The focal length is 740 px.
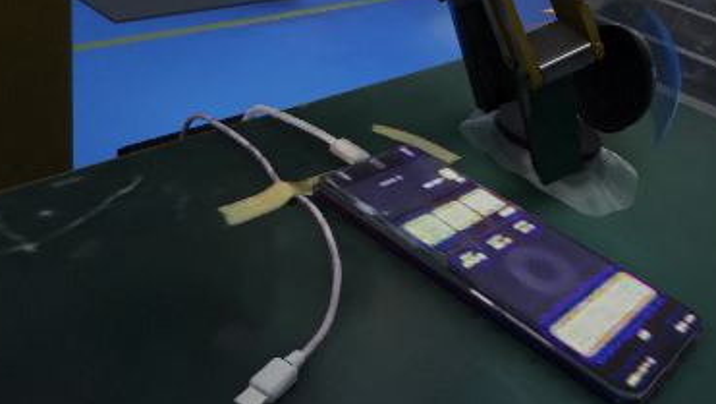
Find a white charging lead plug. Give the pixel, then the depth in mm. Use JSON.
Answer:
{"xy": [251, 403], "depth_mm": 215}

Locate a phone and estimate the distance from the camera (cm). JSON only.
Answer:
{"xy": [433, 227], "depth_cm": 30.7}

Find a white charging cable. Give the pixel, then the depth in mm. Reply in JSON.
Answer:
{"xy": [334, 254], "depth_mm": 285}

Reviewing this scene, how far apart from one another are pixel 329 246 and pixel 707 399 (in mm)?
148

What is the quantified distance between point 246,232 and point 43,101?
1.487 feet

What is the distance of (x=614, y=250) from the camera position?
1.101 ft

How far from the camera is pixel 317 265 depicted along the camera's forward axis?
0.926ft

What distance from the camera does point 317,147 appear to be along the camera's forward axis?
36.0 cm

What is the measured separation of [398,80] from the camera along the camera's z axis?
451 millimetres

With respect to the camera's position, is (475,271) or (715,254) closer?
(475,271)

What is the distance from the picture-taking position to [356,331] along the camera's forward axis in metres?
0.256

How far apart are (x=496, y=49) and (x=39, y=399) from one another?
28.0 cm

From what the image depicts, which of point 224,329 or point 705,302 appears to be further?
point 705,302

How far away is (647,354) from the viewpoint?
26.6 centimetres

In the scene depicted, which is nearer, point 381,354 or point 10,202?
point 381,354

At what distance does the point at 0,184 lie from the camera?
67.0 centimetres

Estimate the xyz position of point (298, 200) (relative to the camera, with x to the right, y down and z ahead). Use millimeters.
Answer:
(-26, -1, 315)

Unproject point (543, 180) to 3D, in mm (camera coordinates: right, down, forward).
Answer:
(90, -10, 358)

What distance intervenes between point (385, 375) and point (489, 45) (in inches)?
8.33

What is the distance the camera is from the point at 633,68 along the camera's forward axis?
0.378 meters
